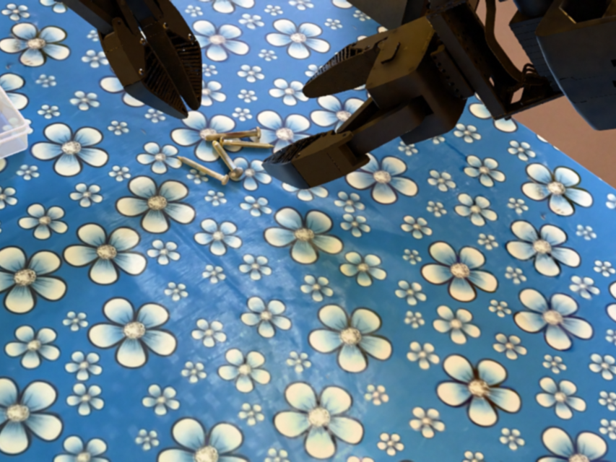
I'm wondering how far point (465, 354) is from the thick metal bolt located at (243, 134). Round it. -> 27cm
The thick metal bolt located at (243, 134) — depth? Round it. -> 87cm
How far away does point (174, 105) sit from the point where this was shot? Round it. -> 81cm
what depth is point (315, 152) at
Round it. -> 71cm
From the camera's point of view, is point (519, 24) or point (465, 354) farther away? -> point (465, 354)
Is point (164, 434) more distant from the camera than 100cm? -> no
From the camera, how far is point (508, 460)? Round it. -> 71cm
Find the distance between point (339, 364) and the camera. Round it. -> 74cm
